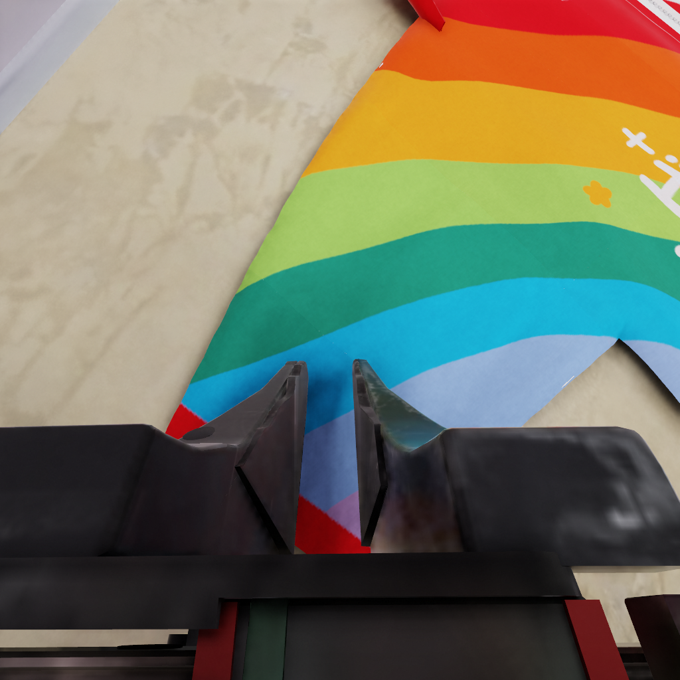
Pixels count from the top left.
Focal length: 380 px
Out of the surface at 87,526 and the surface at 601,409, the one further from the camera is the surface at 601,409.
Comparing how far the surface at 376,455 and the surface at 536,237 are from the camera, the farther is the surface at 536,237.
Judging by eye, the surface at 108,315 is 19.0 centimetres from the camera.
The surface at 291,305 lies at roughly 17.8 centimetres from the camera.
From the lens, the surface at 218,406 is about 16.7 centimetres away.
